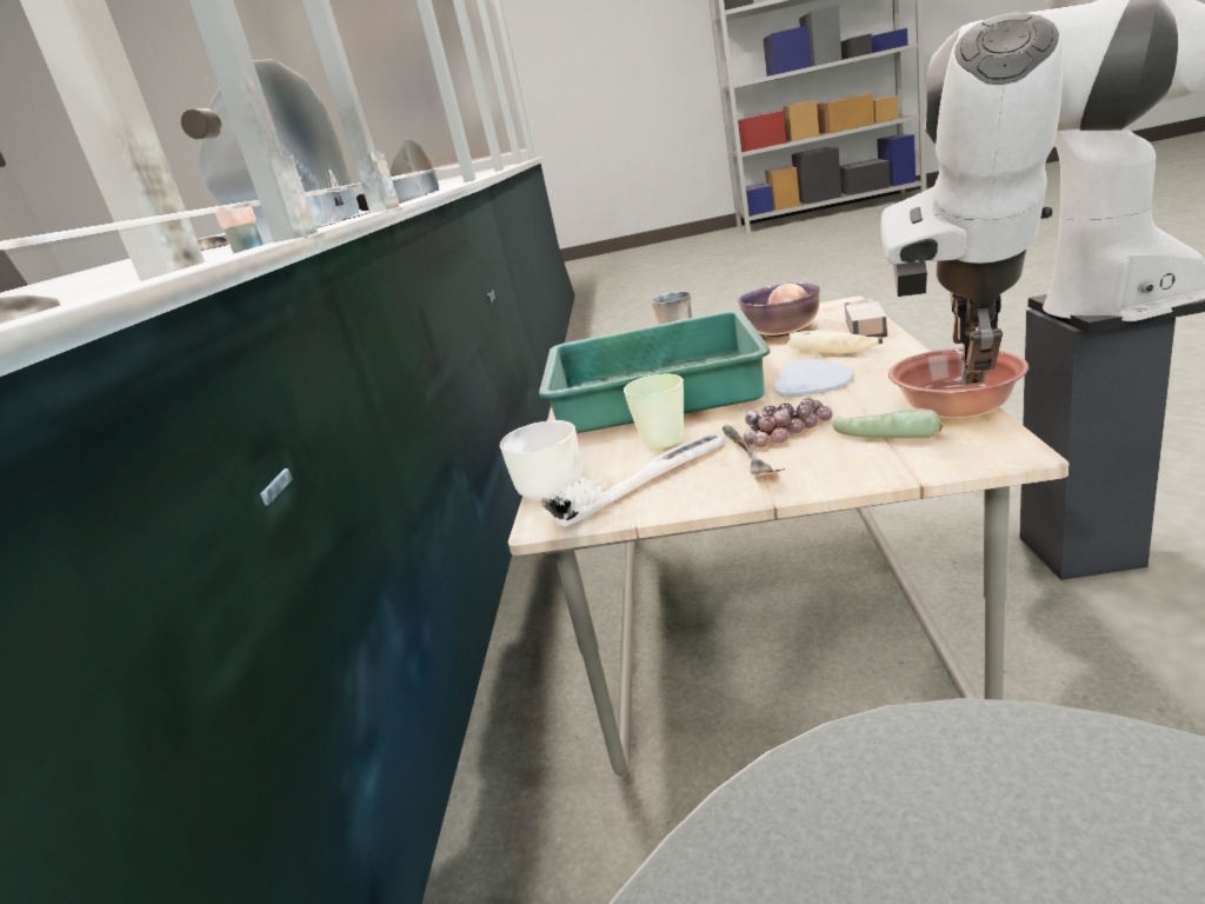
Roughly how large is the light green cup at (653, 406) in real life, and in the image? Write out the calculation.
Real size ≈ 10.3 cm
Opposite edges: (653, 375), (653, 448)
Size in the image = 448 − 375 = 73 px
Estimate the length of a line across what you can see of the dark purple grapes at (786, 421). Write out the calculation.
Real size ≈ 11.7 cm
Opposite edges: (746, 431), (831, 411)
Size in the image = √((831 − 746)² + (431 − 411)²) = 87 px
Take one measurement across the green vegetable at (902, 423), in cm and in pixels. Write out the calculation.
Real size ≈ 12.5 cm
Opposite edges: (832, 423), (942, 423)
Size in the image = 942 − 832 = 110 px
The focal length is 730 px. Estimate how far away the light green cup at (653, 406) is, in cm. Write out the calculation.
Distance from the camera = focal length × real size ÷ size in the image = 730 × 10.3 ÷ 73 = 103.0 cm
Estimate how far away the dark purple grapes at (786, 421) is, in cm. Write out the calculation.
Distance from the camera = focal length × real size ÷ size in the image = 730 × 11.7 ÷ 87 = 98.2 cm
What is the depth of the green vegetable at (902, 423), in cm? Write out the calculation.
Distance from the camera = focal length × real size ÷ size in the image = 730 × 12.5 ÷ 110 = 83.0 cm
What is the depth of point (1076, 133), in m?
1.019
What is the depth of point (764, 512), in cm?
78.3
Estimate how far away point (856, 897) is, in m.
0.313
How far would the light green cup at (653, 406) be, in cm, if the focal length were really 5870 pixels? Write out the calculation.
Distance from the camera = focal length × real size ÷ size in the image = 5870 × 10.3 ÷ 73 = 828.2 cm
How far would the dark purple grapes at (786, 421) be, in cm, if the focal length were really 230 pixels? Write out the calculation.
Distance from the camera = focal length × real size ÷ size in the image = 230 × 11.7 ÷ 87 = 30.9 cm
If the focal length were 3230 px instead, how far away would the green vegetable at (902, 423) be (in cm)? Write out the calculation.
Distance from the camera = focal length × real size ÷ size in the image = 3230 × 12.5 ÷ 110 = 367.0 cm
